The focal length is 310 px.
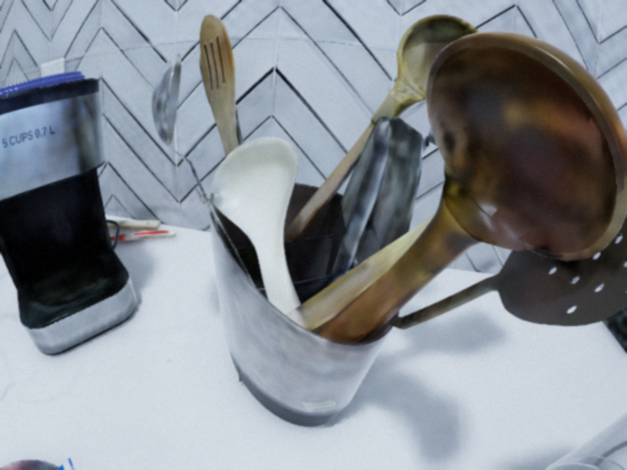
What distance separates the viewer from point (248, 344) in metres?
0.189

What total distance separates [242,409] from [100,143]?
0.263m

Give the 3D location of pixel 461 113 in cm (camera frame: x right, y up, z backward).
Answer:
(6.0, 4.9, -11.0)

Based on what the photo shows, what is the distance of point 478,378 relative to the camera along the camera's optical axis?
0.903 ft

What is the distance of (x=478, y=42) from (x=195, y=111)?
40.9 cm

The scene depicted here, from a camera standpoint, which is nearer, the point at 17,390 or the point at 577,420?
the point at 17,390

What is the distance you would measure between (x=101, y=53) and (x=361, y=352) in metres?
0.546

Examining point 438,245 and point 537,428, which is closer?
point 438,245

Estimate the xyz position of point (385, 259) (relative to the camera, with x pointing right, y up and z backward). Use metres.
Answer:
(0.041, -0.014, -0.176)

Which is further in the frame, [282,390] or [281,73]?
[281,73]

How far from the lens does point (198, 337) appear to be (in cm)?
30.0

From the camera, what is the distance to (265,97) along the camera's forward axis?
1.229ft

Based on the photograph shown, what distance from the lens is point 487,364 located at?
0.291 m

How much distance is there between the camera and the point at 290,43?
336mm

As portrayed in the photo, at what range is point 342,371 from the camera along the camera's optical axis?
15.7 centimetres

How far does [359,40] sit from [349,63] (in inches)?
1.25

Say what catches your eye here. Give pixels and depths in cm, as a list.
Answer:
- white ladle [246,196]: 23.9 cm
- wooden ladle [521,141]: 10.0 cm
- dark grey utensil [353,226]: 21.2 cm
- steel serving spoon [164,127]: 16.7 cm
- wooden spoon [213,68]: 25.1 cm
- coffee machine [91,295]: 26.1 cm

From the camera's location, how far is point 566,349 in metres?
0.303
